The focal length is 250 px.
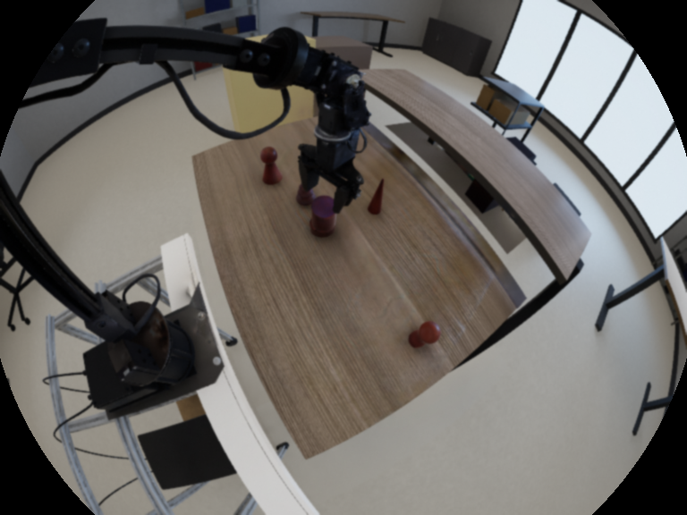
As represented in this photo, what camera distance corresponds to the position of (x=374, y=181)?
46.3 cm

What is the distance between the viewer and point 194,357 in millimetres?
278

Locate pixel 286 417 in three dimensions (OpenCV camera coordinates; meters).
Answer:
(-0.071, 0.199, 0.256)

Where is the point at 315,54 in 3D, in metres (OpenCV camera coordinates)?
(-0.021, -0.154, 0.142)

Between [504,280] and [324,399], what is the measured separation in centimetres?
35.7

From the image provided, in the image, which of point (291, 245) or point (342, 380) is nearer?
point (342, 380)

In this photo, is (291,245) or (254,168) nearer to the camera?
(291,245)

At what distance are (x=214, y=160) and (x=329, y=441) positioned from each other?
1.842 ft

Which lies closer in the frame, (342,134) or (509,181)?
(342,134)

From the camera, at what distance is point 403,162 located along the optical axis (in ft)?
1.633

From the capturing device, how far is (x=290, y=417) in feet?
0.843

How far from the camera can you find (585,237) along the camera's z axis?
0.294 meters

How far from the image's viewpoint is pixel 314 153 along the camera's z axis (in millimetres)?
288

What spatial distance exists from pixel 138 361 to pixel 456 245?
19.00 inches

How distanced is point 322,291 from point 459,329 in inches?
8.39

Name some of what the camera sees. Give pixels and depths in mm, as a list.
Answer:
- purple-topped cylinder [322,223]: 351 mm
- red pawn [267,156]: 385 mm
- red knob-headed peg [421,334]: 275 mm

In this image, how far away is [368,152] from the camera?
51.0 cm

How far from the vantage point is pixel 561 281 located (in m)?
0.251
